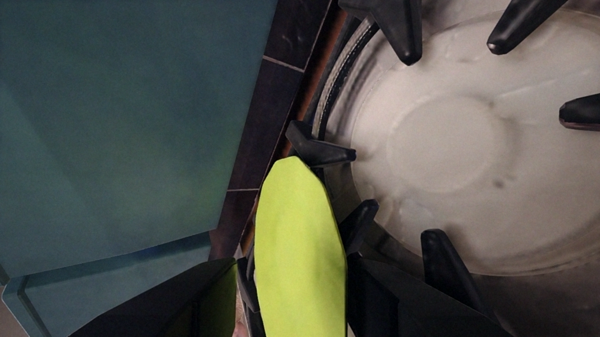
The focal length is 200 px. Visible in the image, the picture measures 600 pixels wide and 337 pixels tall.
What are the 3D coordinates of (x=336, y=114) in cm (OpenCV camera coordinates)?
(2.0, -3.0, 11.4)

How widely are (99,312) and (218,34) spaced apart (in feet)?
0.79

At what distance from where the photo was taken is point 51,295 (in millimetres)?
138

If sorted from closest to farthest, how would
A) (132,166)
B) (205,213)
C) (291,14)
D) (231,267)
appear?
(231,267) → (132,166) → (291,14) → (205,213)

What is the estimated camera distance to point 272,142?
191 mm

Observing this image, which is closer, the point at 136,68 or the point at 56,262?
the point at 136,68

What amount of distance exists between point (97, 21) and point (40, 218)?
0.10 metres

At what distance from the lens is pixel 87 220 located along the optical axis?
0.377 feet

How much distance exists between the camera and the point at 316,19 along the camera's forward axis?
0.14 m

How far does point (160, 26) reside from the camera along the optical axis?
81 mm

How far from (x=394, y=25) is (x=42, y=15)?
0.11 meters

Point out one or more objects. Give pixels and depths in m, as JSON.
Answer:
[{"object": "lime green plate", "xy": [287, 202], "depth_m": 0.111}]

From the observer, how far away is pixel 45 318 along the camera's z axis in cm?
14.9

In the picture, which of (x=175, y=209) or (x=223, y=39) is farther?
(x=175, y=209)

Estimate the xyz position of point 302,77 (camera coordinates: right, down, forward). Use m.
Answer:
(0.002, -0.072, 0.163)

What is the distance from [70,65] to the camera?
0.07 meters

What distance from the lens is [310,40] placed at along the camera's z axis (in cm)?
14.8

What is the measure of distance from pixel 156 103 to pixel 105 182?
2.04 inches
